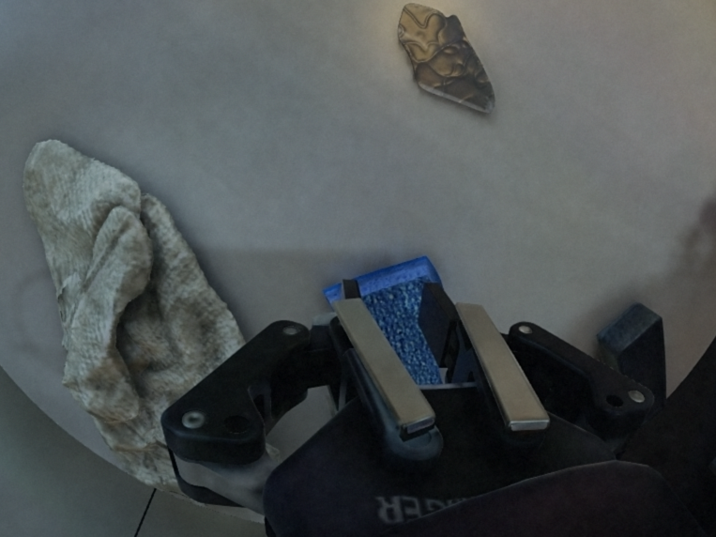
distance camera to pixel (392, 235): 22 centimeters.
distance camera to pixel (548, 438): 8 centimeters.
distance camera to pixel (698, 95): 19 centimeters.
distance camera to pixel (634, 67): 19 centimeters.
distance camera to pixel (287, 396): 12 centimeters.
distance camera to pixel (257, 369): 9 centimeters.
